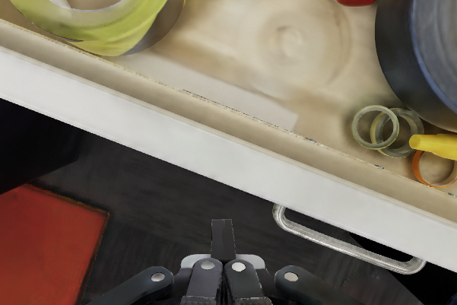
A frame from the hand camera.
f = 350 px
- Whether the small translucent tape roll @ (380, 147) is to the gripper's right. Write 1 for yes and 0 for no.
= 1
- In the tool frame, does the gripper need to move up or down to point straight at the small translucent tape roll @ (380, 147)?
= up
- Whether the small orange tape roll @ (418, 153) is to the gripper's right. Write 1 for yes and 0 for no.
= 1
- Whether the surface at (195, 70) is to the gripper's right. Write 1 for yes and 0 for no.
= 0
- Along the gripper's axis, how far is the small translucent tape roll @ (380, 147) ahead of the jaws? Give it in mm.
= 71
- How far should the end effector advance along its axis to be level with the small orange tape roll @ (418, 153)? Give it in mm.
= 81
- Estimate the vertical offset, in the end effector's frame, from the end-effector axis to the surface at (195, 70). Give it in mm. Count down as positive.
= -79
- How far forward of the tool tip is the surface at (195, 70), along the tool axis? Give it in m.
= 0.091
